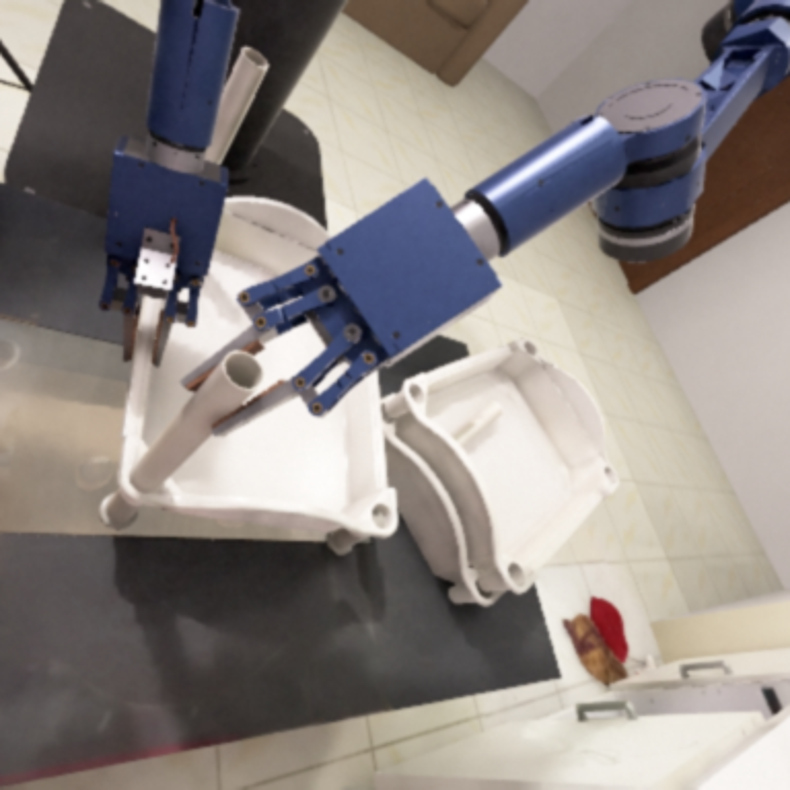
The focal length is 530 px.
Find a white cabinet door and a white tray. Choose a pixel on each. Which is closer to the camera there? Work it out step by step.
White cabinet door: at (727, 673), depth ≈ 118.0 cm
White tray: at (529, 484), depth ≈ 81.9 cm
Depths: 81.9 < 118.0
Closer to the camera: white tray
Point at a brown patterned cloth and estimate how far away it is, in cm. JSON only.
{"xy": [609, 669], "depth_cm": 143.8}
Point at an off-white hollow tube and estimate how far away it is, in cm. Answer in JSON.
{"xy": [151, 470], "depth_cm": 39.4}
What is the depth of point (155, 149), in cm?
38.1
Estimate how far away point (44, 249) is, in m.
0.577
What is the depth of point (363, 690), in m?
0.561
